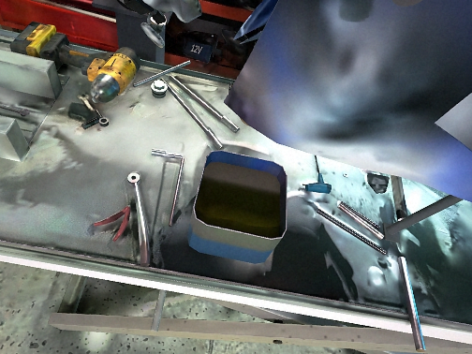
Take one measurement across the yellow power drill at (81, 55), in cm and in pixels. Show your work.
True size ≈ 28.7 cm
Opposite edges: (29, 23), (128, 84)
Size in pixels = √((128 − 29)² + (84 − 23)²) = 116 px
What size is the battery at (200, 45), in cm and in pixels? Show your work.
True size ≈ 20.9 cm
Opposite edges: (176, 42), (215, 48)
Size in pixels = √((215 − 176)² + (48 − 42)²) = 39 px
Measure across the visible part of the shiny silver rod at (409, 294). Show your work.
True size ≈ 18.3 cm
Opposite edges: (401, 256), (421, 351)
Size in pixels = √((421 − 401)² + (351 − 256)²) = 97 px
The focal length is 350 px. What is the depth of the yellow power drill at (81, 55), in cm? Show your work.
Depth = focal length × true size / size in pixels = 350 × 28.7 / 116 = 86.6 cm
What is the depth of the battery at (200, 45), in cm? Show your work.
Depth = focal length × true size / size in pixels = 350 × 20.9 / 39 = 187.6 cm
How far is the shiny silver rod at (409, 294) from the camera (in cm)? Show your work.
Depth = focal length × true size / size in pixels = 350 × 18.3 / 97 = 66.0 cm
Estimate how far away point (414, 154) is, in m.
0.41
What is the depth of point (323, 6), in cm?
34.3
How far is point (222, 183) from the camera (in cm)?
65.4
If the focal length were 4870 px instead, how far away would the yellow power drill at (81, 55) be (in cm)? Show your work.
Depth = focal length × true size / size in pixels = 4870 × 28.7 / 116 = 1204.9 cm
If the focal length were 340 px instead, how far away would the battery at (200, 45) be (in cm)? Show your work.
Depth = focal length × true size / size in pixels = 340 × 20.9 / 39 = 182.2 cm
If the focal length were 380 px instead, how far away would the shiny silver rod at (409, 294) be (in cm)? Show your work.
Depth = focal length × true size / size in pixels = 380 × 18.3 / 97 = 71.7 cm
